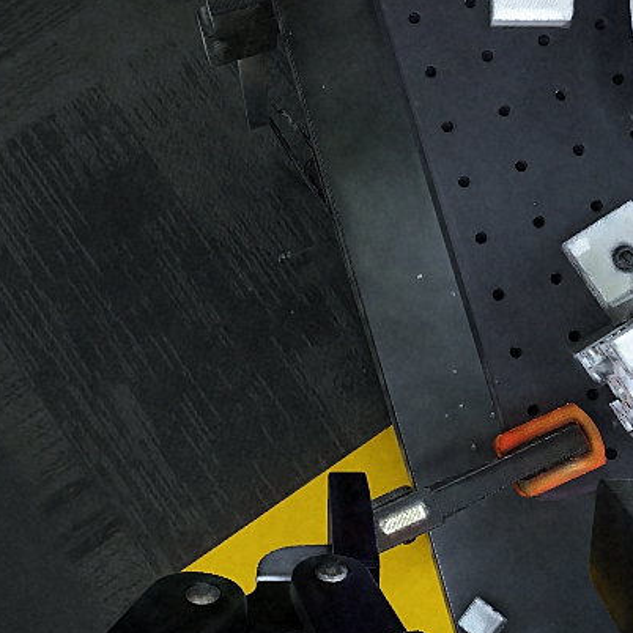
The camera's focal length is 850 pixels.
[request] Range to the spot at pixel column 392, row 125 (cm)? Tell me briefly.
[reply] It's roughly 39.0 centimeters from the lens.
[request] Could you work out the distance between the spot at pixel column 257, row 194 and the small silvery-white block @ column 477, row 625 (cm)? Tell me briefly.
[reply] Roughly 87.0 centimeters.
[request] Is the gap between the camera and the small silvery-white block @ column 477, row 625 smaller than 20 centimeters? Reply YES or NO.
[reply] NO
[request] Tell me the distance from the viewpoint to the spot at pixel column 167, row 391. [cm] Tell me briefly.
[reply] About 110.9 centimeters from the camera.
[request] Not the pixel distance, the real one: how far is the spot at pixel column 435, row 145 from the spot at pixel column 147, row 570 (cm)? Tell me briefly.
[reply] Around 84.3 centimeters, point to point.
[request] The spot at pixel column 359, row 59 or the spot at pixel column 252, row 270: which one is farther away from the camera? Tell me briefly.
[reply] The spot at pixel column 252, row 270 is the more distant one.
